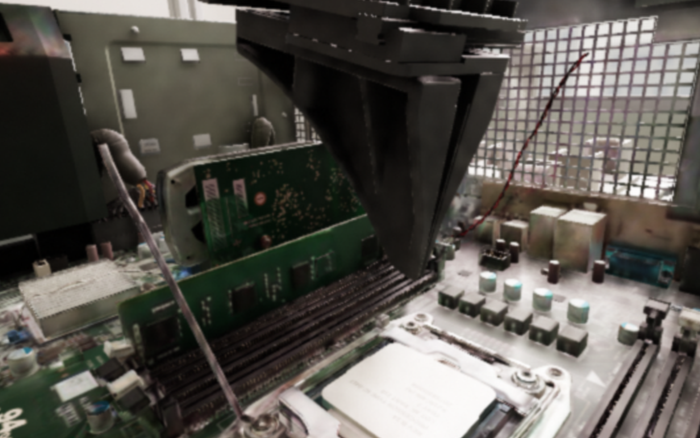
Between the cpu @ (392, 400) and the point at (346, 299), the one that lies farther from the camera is the point at (346, 299).
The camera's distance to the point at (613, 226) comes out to 23.0 cm.
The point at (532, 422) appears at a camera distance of 12.5 cm.
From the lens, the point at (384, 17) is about 10.9 cm away.
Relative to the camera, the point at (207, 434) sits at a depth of 13.2 cm.
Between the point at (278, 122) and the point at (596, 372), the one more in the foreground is the point at (596, 372).
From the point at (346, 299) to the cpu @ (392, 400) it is 6.9 cm.
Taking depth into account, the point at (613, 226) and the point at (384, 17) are 18.7 cm apart.
